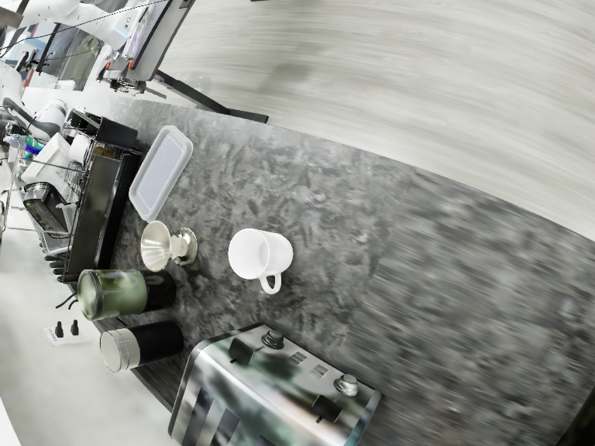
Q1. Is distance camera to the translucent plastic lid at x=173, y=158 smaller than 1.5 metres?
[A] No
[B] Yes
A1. [B]

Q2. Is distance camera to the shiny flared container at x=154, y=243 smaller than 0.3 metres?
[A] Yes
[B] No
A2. [B]

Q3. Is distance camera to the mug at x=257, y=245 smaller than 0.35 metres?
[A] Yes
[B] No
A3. [B]

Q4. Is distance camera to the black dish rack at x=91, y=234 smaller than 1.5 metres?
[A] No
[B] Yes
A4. [B]

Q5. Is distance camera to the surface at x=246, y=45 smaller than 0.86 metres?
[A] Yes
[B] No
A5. [B]

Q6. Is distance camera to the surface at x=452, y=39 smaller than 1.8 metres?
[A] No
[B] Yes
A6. [B]

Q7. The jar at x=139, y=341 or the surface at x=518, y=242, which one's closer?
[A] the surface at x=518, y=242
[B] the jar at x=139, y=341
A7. [A]

